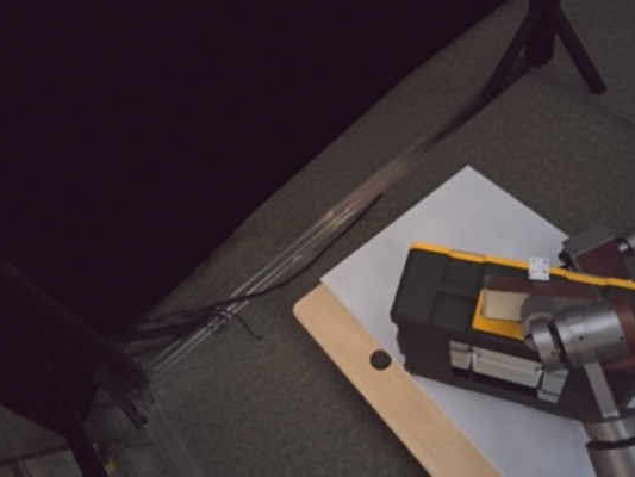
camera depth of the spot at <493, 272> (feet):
3.3
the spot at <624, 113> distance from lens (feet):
7.2
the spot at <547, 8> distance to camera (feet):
7.1
